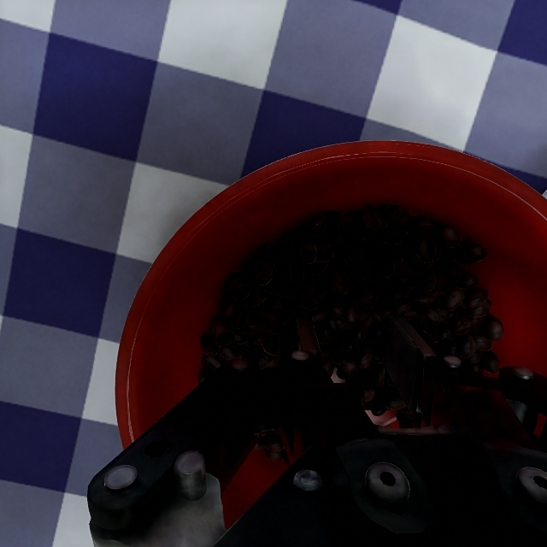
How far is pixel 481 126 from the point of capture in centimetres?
16.7

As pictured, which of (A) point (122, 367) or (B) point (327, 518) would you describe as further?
(A) point (122, 367)

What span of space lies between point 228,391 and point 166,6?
14.8 cm

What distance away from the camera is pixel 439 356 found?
0.422 feet

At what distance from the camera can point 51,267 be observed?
6.93 inches

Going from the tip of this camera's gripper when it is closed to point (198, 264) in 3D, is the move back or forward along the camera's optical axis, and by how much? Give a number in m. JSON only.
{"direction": "back", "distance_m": 0.037}

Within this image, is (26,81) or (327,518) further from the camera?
(26,81)

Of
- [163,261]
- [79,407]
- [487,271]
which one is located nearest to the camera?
[163,261]

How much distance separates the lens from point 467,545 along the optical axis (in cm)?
6.6

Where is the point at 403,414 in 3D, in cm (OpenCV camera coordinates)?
(5.7, 6.2, 17.8)

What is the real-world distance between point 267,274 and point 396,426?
0.307ft

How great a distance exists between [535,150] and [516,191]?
71 millimetres

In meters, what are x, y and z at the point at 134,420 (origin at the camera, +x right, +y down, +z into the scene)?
(-0.044, 0.047, 0.129)

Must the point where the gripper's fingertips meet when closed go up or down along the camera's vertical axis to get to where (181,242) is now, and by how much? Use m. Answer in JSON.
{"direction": "up", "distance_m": 0.036}

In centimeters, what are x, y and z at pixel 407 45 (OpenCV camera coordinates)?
(5.3, -9.1, 16.1)

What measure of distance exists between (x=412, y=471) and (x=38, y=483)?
0.646 ft

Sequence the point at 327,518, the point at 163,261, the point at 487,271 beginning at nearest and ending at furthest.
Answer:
1. the point at 327,518
2. the point at 163,261
3. the point at 487,271

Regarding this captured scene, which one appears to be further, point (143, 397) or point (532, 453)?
point (143, 397)

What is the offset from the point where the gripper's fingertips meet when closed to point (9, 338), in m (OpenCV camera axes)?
(-0.148, 0.003, 0.011)

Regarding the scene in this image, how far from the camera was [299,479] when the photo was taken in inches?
3.09

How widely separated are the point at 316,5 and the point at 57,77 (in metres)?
0.107

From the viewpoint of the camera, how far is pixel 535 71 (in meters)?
0.163

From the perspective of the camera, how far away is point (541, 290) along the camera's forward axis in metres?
0.138

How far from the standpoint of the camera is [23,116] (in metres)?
0.165

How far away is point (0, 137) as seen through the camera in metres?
0.166

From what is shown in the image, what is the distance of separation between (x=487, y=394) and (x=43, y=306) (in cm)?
17.5

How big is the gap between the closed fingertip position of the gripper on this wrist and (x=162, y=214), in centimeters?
9.3
